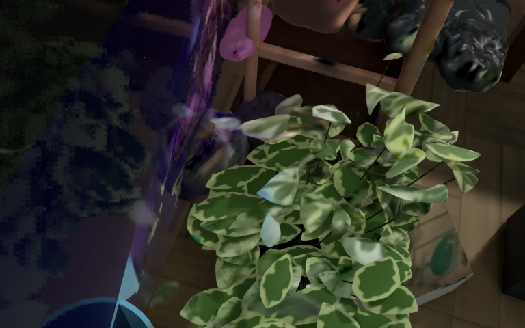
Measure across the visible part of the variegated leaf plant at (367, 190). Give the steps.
Physical size ≈ 28.4 cm
Endpoints: (210, 190), (469, 190)
Apparent size = 469 - 210 = 259 px
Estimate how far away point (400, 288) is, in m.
0.396
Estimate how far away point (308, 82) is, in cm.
77.1
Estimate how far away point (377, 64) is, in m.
0.612
